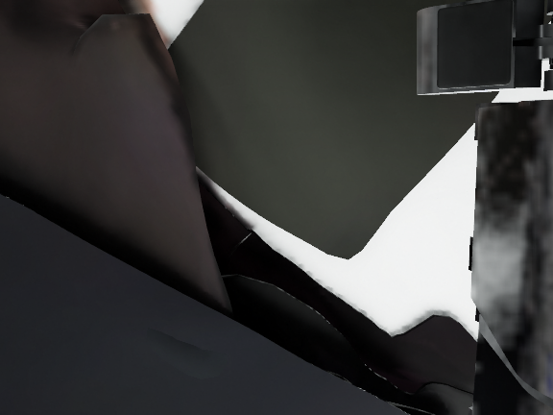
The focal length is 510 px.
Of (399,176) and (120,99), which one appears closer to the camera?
(120,99)

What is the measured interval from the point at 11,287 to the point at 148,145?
0.178 ft

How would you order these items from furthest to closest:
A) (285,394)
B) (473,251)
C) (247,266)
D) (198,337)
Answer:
(247,266), (285,394), (198,337), (473,251)

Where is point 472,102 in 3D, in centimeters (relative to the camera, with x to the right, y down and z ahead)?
(8.5, -4.6, 21.9)

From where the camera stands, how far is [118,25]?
0.15m

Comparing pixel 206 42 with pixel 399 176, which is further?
pixel 399 176

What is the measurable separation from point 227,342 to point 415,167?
116 millimetres

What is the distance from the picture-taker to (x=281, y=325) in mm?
212

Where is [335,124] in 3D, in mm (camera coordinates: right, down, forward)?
(24, -34, 205)

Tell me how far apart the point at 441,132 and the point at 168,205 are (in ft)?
0.42

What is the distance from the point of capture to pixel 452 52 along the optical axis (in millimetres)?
131

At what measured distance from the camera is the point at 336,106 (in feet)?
0.66

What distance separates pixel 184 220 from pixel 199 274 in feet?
0.06

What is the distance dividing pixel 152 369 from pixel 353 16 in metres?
0.14

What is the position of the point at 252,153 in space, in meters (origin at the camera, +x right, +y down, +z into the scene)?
(-0.009, -0.021, 0.200)

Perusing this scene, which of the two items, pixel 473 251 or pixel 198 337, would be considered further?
pixel 198 337

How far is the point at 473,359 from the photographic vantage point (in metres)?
0.30

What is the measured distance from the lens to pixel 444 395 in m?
0.31

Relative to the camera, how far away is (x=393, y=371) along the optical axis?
0.948ft

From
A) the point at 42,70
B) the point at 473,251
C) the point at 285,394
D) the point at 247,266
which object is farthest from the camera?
the point at 247,266

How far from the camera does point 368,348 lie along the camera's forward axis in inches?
10.78

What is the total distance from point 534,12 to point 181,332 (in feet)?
0.44

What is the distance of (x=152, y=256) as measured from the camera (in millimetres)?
162
